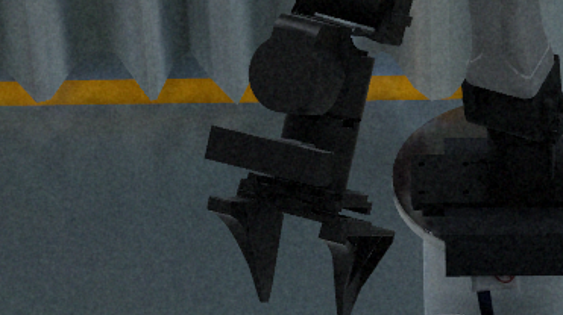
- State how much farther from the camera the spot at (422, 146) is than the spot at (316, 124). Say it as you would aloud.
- Sixty-three centimetres
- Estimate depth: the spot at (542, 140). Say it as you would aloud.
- Two hundred seventy-five centimetres
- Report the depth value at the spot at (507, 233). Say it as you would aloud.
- Two hundred seventy-eight centimetres
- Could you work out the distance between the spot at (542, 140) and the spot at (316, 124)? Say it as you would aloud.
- Forty-six centimetres
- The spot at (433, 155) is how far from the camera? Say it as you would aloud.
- Two hundred eighty-six centimetres
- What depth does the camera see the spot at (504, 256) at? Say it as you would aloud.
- Two hundred eighty centimetres
